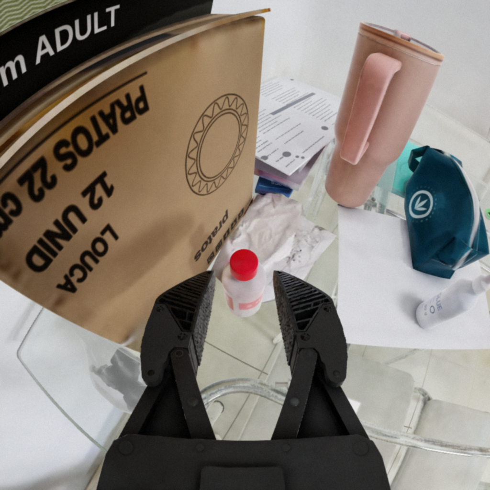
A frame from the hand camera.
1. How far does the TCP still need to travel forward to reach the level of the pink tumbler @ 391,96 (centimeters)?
Approximately 9.6 cm.
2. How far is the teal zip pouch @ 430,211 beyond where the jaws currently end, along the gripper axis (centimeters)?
Approximately 13.8 cm.
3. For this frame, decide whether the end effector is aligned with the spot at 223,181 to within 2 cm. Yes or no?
No.
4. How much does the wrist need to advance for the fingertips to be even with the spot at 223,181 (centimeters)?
Approximately 9.0 cm.
